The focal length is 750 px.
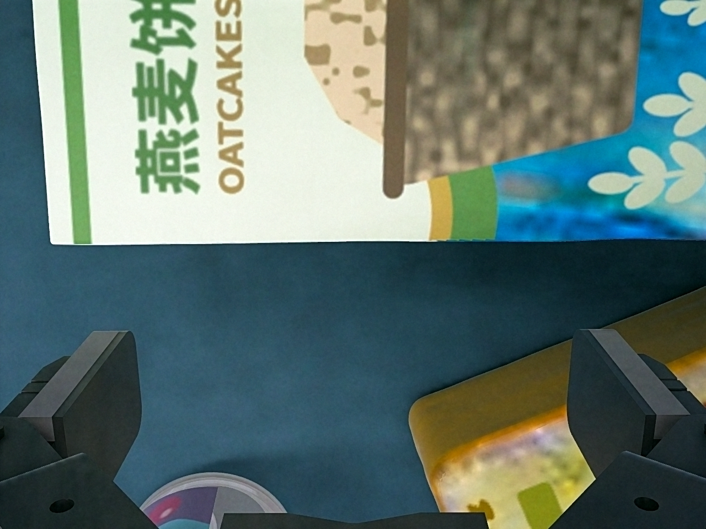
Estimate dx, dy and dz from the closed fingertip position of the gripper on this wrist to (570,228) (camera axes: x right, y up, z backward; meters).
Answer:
(0.053, 0.029, -0.030)

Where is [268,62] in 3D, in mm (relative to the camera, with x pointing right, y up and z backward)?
(-19, 46, -172)

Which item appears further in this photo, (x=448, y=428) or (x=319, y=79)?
(x=448, y=428)

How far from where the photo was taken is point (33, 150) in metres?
0.221

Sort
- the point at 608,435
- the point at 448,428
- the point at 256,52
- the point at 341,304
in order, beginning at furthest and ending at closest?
the point at 341,304 > the point at 448,428 > the point at 256,52 > the point at 608,435

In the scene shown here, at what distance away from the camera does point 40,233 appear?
22.6 centimetres

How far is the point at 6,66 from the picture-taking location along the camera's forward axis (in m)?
0.216

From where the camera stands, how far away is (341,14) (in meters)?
0.171

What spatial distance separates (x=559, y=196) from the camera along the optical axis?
0.600ft

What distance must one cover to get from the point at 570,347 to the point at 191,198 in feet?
0.414

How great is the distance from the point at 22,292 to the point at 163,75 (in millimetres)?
97

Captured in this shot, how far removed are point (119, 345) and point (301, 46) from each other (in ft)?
0.262

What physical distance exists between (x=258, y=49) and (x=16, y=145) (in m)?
0.093

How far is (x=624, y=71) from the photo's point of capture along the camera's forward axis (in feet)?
0.583

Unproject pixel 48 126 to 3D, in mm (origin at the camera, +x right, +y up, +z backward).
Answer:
(-70, 32, -172)

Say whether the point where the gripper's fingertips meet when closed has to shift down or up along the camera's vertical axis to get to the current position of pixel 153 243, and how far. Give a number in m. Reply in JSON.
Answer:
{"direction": "up", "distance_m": 0.025}

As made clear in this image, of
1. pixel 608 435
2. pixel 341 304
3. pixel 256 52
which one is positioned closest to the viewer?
pixel 608 435

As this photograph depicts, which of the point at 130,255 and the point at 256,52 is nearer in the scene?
the point at 256,52

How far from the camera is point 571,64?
17.7 cm

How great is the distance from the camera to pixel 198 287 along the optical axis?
23.3cm

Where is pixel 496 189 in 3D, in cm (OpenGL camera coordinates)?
(3.5, 1.8, -18.1)

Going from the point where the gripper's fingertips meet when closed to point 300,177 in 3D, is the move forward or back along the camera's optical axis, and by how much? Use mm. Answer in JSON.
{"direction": "forward", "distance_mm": 23}

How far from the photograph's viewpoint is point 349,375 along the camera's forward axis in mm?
242

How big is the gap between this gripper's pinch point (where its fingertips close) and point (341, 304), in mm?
83

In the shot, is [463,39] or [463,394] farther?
[463,394]

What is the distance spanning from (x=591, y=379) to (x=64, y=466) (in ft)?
0.296

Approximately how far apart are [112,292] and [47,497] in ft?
0.515
